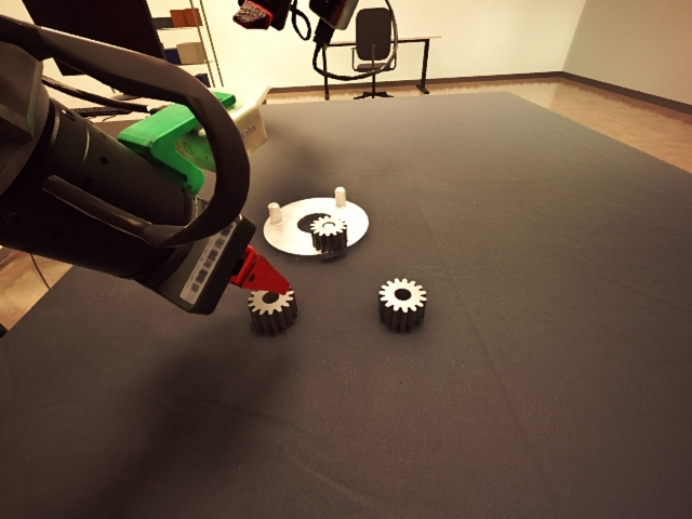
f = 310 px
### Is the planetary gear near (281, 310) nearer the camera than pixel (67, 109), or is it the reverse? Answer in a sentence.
The planetary gear near (281, 310) and pixel (67, 109) differ in depth, and the closer of them is pixel (67, 109).

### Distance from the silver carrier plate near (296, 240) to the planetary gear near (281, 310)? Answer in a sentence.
A straight line from the planetary gear near (281, 310) to the silver carrier plate near (296, 240) would be 0.130 m long.

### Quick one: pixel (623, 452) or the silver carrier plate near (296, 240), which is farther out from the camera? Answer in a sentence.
For the silver carrier plate near (296, 240) versus pixel (623, 452), the deeper object is the silver carrier plate near (296, 240).

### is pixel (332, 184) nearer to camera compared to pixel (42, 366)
No.

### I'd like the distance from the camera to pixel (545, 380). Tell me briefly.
Measured from the camera, pixel (545, 380) is 0.236 m away.

